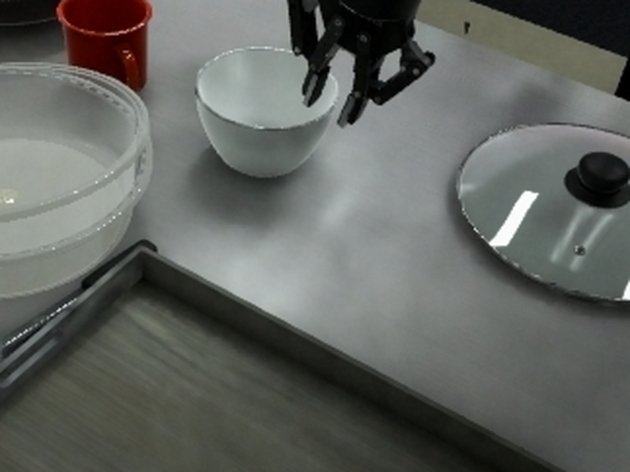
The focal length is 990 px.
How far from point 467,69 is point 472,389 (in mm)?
450

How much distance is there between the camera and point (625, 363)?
79.7 cm

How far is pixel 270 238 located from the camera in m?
0.86

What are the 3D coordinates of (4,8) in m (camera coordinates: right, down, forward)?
(-0.322, -0.236, 1.025)

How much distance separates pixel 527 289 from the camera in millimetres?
849

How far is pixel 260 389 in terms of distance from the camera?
73.4 centimetres

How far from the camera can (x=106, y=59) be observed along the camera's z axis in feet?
3.14

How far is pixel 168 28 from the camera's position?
1.10 metres

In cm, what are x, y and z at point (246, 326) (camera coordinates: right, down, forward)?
(-5.3, 7.0, 76.8)

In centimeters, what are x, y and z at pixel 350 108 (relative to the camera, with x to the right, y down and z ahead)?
(3.0, -10.9, 85.3)

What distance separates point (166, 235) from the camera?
85.5 centimetres

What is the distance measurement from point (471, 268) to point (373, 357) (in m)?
0.14

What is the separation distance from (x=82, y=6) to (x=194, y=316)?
15.32 inches

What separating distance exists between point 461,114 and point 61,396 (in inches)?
20.56

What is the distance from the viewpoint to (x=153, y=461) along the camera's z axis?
678mm

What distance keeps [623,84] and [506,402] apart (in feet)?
5.86

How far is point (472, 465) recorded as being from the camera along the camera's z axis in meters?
0.70

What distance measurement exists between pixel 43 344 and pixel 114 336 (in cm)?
5.4
